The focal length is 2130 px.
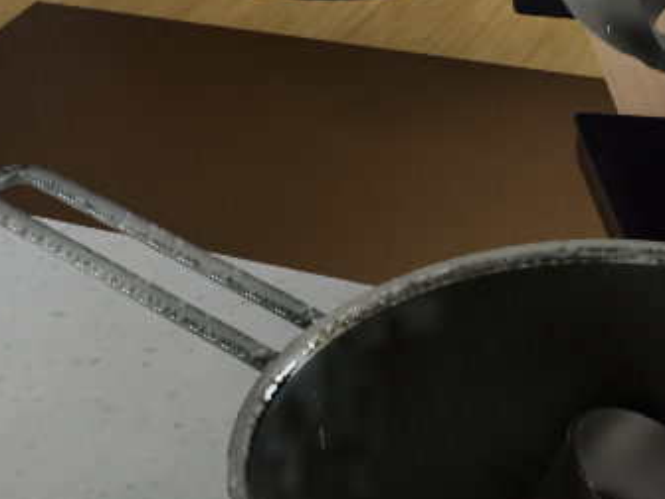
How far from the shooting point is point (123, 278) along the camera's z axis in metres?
0.610

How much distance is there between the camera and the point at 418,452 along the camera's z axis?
24.35 inches

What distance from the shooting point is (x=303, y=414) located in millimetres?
577

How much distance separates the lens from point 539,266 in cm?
59.8

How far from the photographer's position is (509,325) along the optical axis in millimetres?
608

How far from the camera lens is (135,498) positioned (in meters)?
0.698

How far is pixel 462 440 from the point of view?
62.4cm
